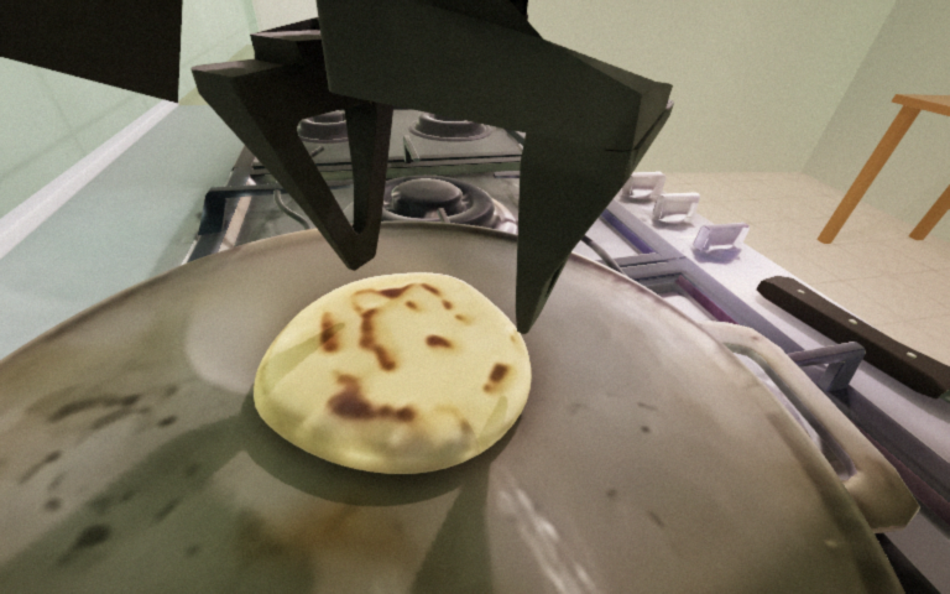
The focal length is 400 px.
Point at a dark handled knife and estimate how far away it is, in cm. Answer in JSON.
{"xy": [823, 314], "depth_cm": 26.5}
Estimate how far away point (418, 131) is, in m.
0.599
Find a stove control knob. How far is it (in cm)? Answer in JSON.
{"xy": [716, 236], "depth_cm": 34.0}
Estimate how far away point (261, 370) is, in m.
0.151
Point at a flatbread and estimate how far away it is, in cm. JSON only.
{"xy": [327, 373], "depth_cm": 14.8}
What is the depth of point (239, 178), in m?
0.411
